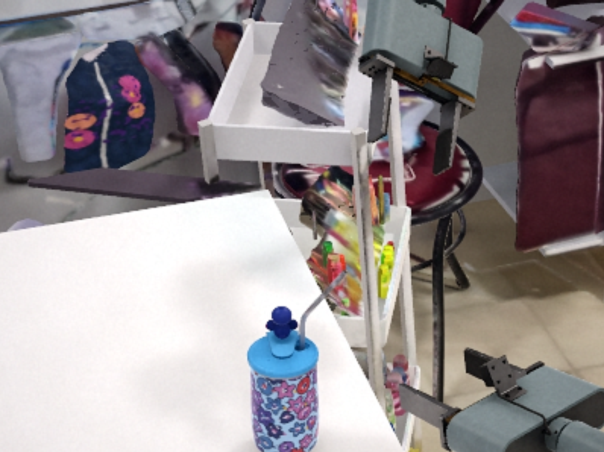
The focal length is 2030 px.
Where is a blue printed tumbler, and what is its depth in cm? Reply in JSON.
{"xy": [293, 423], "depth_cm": 225.0}
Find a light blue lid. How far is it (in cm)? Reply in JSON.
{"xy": [275, 363], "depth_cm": 222.7}
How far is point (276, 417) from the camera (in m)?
2.25
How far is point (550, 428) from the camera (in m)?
2.05
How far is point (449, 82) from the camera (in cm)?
239.2
